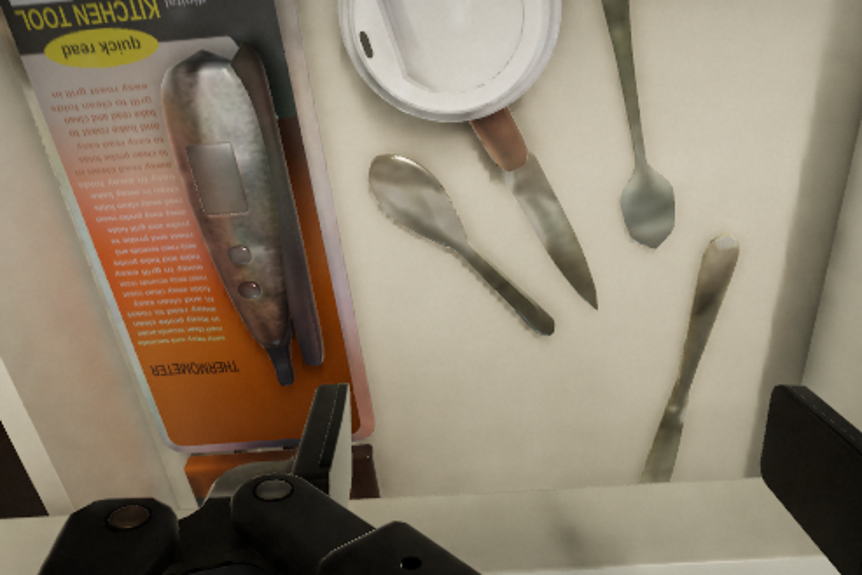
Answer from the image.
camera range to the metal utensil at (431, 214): 37.5 centimeters
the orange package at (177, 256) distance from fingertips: 26.9 centimeters
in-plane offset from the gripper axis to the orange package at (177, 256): left: 14.8 centimeters, down: 2.3 centimeters
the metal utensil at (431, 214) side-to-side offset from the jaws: left: 2.2 centimeters
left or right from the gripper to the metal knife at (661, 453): right
